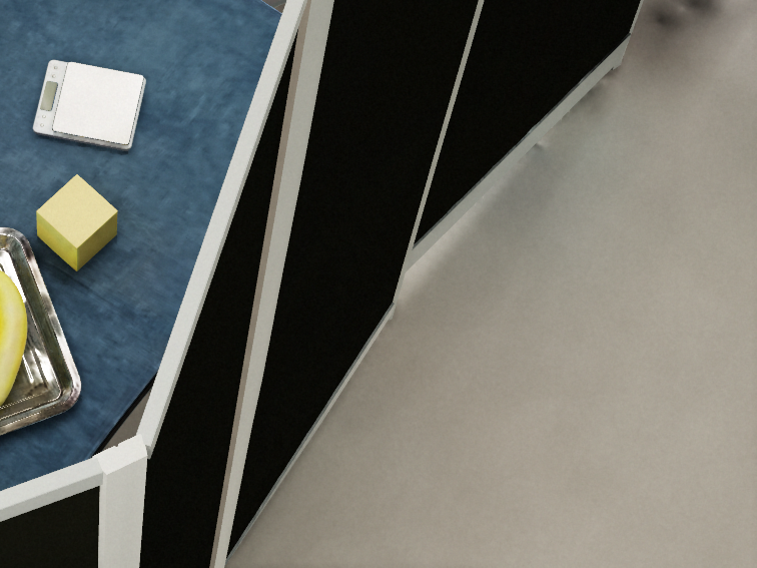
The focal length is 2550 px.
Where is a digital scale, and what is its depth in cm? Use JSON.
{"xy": [82, 98], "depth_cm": 316.5}
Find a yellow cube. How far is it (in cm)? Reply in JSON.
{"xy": [63, 219], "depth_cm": 304.0}
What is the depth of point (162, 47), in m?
3.219
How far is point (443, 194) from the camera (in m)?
3.687
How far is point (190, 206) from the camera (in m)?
3.133
